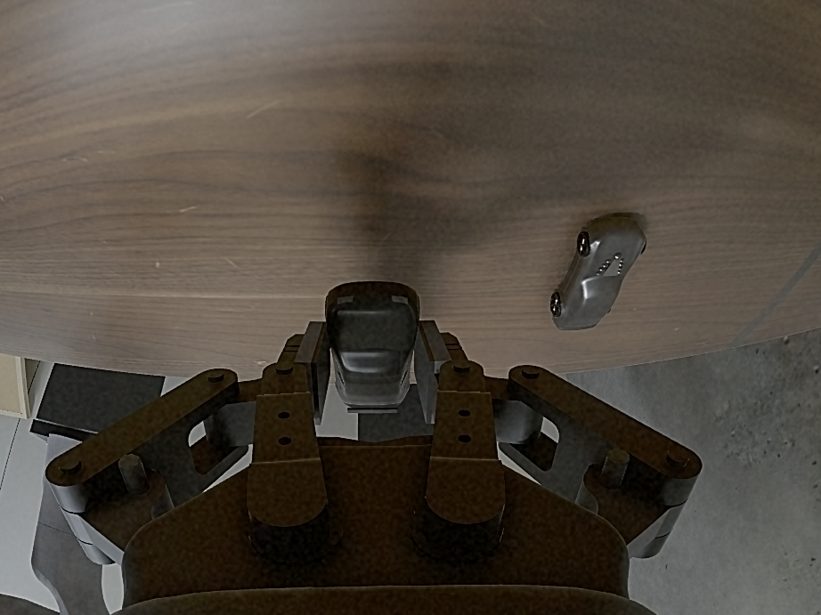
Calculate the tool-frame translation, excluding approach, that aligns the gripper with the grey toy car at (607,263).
right: 107 millimetres; up: 26 millimetres

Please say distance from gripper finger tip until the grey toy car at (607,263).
113 millimetres

